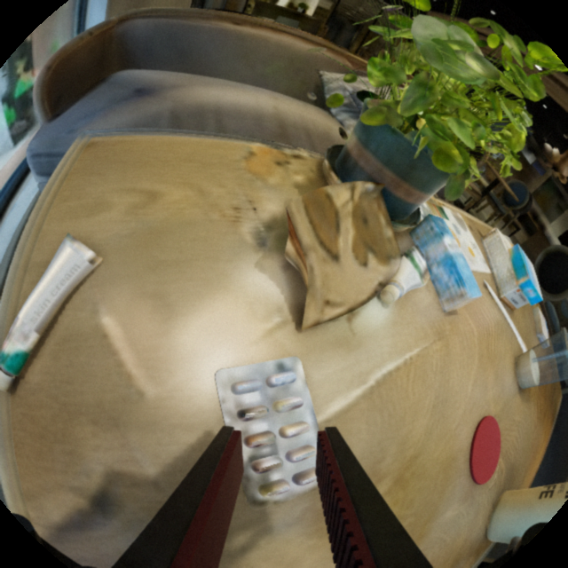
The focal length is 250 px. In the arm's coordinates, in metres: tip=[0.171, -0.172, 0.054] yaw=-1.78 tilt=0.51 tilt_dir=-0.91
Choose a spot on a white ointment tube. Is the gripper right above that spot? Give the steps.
White ointment tube: pixel (62, 276)
Where the gripper would land: (252, 440)
Offset right in the picture ≈ -0.136 m
Offset up in the picture ≈ 0.079 m
Picture right, in the arm's axes = (cos(yaw), sin(yaw)) = (cos(-1.78), sin(-1.78)) = (-0.208, -0.978)
Picture up, in the arm's axes = (-sin(yaw), cos(yaw)) = (0.978, -0.208)
Move = offset right × picture right + offset up × picture up = -0.136 × (-0.208, -0.978) + 0.079 × (0.978, -0.208) = (0.106, 0.117) m
New position = tip + move = (0.171, -0.172) + (0.106, 0.117) = (0.277, -0.055) m
Length of the move = √(0.106² + 0.117²) = 0.158 m
Lined up (within 0.02 m)? 0.158 ≥ 0.02, so no
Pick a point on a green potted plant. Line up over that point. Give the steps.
Green potted plant: pixel (383, 134)
Where the gripper would land: (252, 440)
Offset right in the picture ≈ 0.093 m
Offset up in the picture ≈ 0.243 m
Picture right, in the arm's axes = (cos(yaw), sin(yaw)) = (cos(-1.78), sin(-1.78)) = (-0.208, -0.978)
Picture up, in the arm's axes = (-sin(yaw), cos(yaw)) = (0.978, -0.208)
Move = offset right × picture right + offset up × picture up = 0.093 × (-0.208, -0.978) + 0.243 × (0.978, -0.208) = (0.218, -0.141) m
New position = tip + move = (0.171, -0.172) + (0.218, -0.141) = (0.389, -0.313) m
Length of the move = √(0.218² + (-0.141)²) = 0.260 m
Lined up before the move (within 0.02 m)? 0.260 ≥ 0.02, so no
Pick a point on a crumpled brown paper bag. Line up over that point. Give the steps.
Crumpled brown paper bag: pixel (354, 246)
Where the gripper would land: (252, 440)
Offset right in the picture ≈ 0.081 m
Offset up in the picture ≈ 0.148 m
Picture right, in the arm's axes = (cos(yaw), sin(yaw)) = (cos(-1.78), sin(-1.78)) = (-0.208, -0.978)
Picture up, in the arm's axes = (-sin(yaw), cos(yaw)) = (0.978, -0.208)
Move = offset right × picture right + offset up × picture up = 0.081 × (-0.208, -0.978) + 0.148 × (0.978, -0.208) = (0.128, -0.110) m
New position = tip + move = (0.171, -0.172) + (0.128, -0.110) = (0.299, -0.282) m
Length of the move = √(0.128² + (-0.110)²) = 0.169 m
Lined up before the move (within 0.02 m)? 0.169 ≥ 0.02, so no
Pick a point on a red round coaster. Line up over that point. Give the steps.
Red round coaster: pixel (483, 445)
Where the gripper would land: (252, 440)
Offset right in the picture ≈ 0.264 m
Offset up in the picture ≈ -0.059 m
Picture right, in the arm's axes = (cos(yaw), sin(yaw)) = (cos(-1.78), sin(-1.78)) = (-0.208, -0.978)
Picture up, in the arm's axes = (-sin(yaw), cos(yaw)) = (0.978, -0.208)
Move = offset right × picture right + offset up × picture up = 0.264 × (-0.208, -0.978) + (-0.059) × (0.978, -0.208) = (-0.113, -0.246) m
New position = tip + move = (0.171, -0.172) + (-0.113, -0.246) = (0.058, -0.418) m
Length of the move = √((-0.113)² + (-0.246)²) = 0.271 m
Lined up before the move (within 0.02 m)? 0.271 ≥ 0.02, so no
